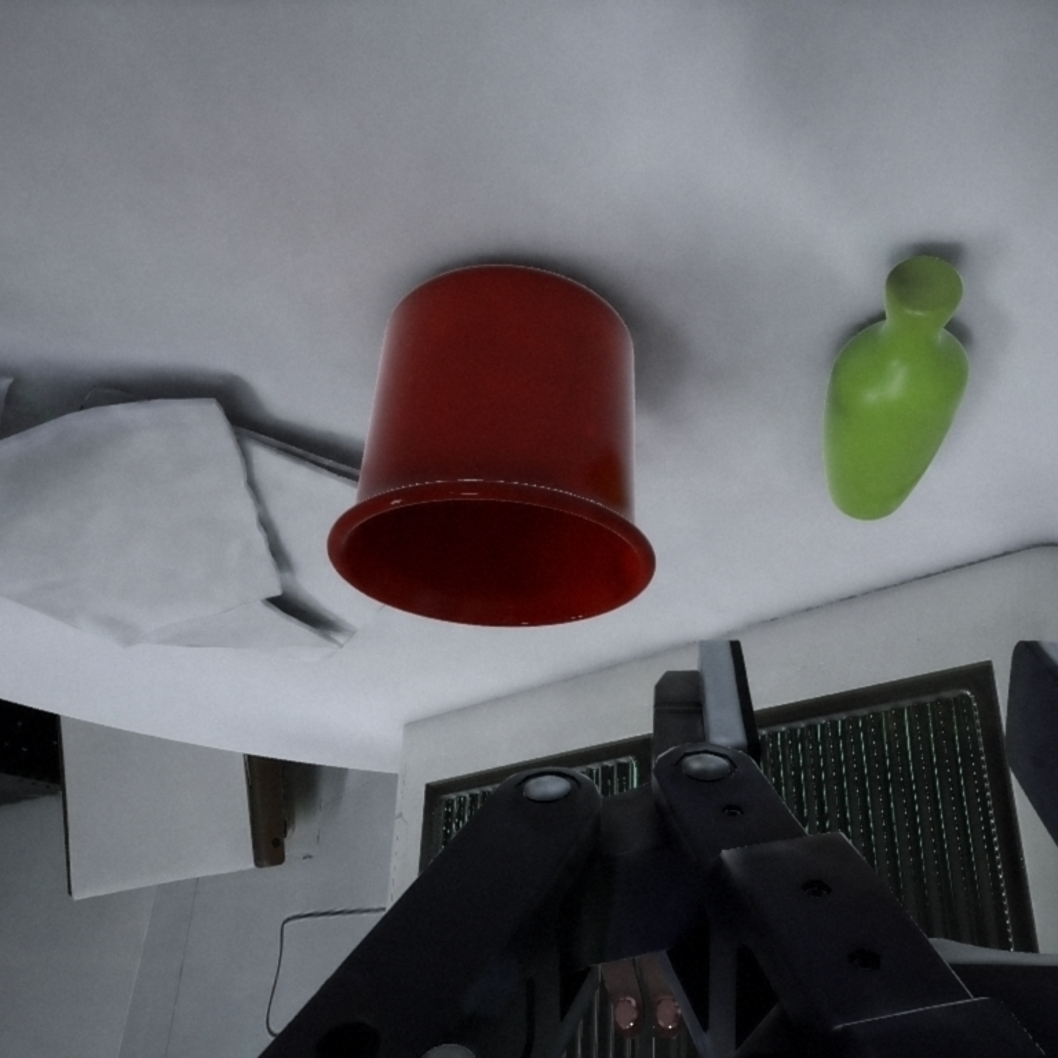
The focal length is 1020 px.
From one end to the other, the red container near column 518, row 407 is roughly 11.3 centimetres.
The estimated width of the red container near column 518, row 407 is 7.5 centimetres.
